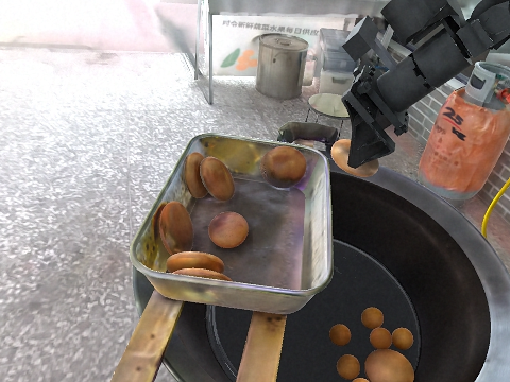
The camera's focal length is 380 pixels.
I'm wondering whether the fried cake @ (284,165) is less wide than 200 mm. Yes.
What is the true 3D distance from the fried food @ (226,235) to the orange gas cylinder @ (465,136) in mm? 1424 mm.
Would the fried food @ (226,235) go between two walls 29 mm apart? No.
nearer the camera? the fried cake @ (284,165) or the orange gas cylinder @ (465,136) The fried cake.
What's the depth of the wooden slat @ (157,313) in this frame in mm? 471 mm.
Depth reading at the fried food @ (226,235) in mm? 563 mm.
